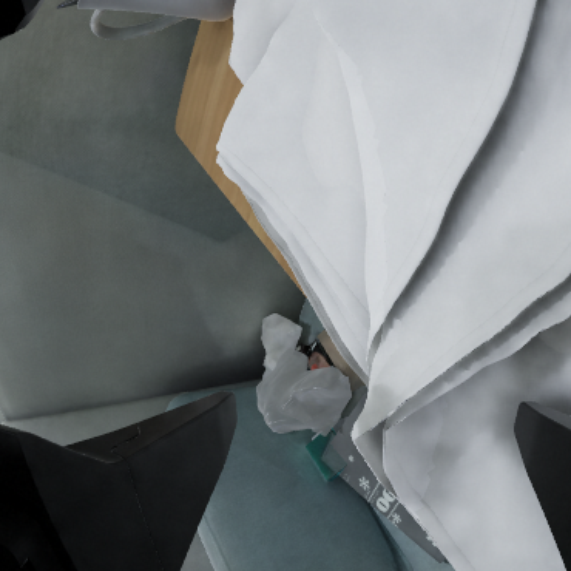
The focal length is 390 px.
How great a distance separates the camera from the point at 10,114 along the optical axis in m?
0.37

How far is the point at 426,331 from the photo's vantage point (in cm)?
10.9

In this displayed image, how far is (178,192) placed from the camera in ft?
1.81

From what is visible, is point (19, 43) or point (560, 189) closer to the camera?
point (560, 189)

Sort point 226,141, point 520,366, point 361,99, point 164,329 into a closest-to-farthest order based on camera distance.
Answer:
1. point 520,366
2. point 361,99
3. point 226,141
4. point 164,329

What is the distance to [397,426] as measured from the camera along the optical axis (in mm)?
119

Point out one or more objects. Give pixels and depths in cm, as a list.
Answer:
- translucent bag (314, 402): 57.2 cm

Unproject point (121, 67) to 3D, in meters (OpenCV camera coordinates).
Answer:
(-0.207, -0.266, 0.401)

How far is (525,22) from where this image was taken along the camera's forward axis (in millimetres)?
74

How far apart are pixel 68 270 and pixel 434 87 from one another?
576 mm

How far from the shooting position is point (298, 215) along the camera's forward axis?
0.19 m

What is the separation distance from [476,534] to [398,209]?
0.12 meters

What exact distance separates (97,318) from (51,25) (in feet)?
1.50

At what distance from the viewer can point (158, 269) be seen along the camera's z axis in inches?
24.37

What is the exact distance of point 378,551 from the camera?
0.53 m

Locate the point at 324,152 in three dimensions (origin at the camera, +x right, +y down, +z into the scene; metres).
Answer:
(0.017, -0.064, 0.179)

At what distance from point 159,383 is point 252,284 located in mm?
298

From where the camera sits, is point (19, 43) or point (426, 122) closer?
point (426, 122)
